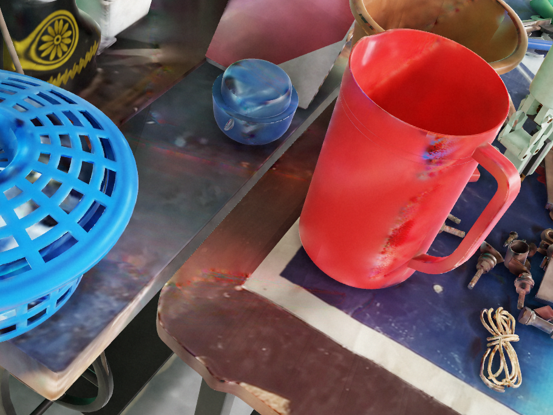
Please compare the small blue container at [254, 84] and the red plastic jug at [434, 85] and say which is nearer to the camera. The red plastic jug.
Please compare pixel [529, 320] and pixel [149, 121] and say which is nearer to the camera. Pixel [529, 320].
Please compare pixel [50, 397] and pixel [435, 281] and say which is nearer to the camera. Pixel [50, 397].
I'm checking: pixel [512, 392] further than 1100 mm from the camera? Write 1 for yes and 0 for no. 0
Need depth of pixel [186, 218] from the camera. 609 mm.
